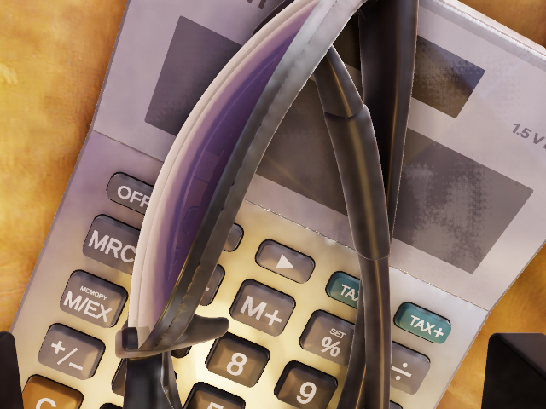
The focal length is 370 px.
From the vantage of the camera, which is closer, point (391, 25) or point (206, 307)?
point (391, 25)

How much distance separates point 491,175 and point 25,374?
11.2 cm

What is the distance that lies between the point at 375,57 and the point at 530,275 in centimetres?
7.4

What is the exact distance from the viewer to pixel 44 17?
7.9 centimetres

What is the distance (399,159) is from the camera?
0.212 feet

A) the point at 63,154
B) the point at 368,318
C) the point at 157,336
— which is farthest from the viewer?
the point at 63,154

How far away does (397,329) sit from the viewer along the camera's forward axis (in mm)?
87

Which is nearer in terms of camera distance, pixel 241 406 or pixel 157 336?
pixel 157 336

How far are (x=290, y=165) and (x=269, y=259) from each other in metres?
0.021

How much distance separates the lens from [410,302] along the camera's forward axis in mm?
86

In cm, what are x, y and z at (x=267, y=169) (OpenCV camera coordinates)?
(-0.1, -0.8, 7.9)

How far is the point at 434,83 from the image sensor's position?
0.072m

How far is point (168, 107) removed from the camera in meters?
0.076

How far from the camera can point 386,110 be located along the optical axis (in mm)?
62

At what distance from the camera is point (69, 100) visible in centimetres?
8.8

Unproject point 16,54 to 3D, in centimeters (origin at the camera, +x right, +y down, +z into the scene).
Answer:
(-5.5, -3.2, 8.0)

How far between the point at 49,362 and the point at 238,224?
53 mm
